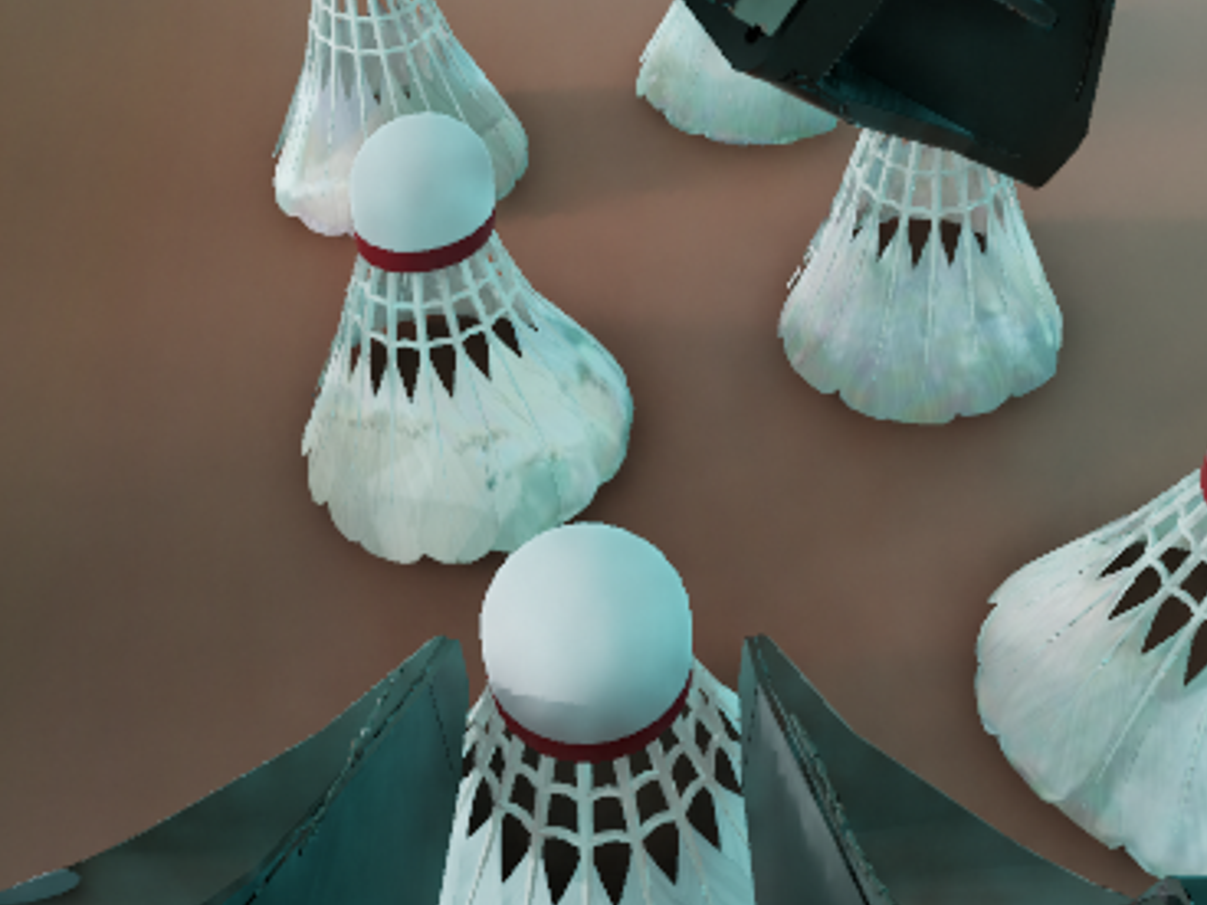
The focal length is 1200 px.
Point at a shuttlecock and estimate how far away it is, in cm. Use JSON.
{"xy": [500, 441], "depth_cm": 21.0}
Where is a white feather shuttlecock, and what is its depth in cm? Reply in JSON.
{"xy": [575, 631], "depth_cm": 12.3}
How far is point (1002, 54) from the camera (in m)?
0.184
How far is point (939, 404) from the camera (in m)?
0.236
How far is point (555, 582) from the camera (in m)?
0.125
